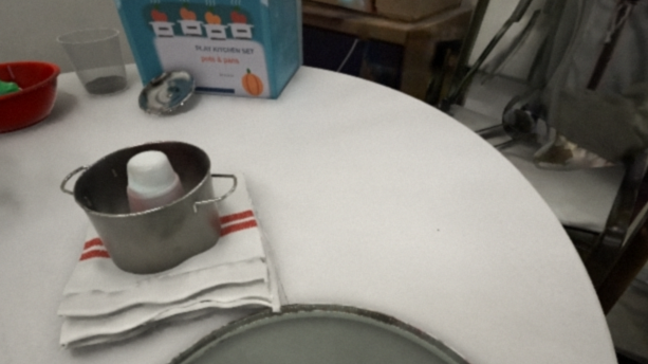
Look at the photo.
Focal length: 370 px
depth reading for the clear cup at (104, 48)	55.8 centimeters
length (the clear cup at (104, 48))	11.5 centimeters
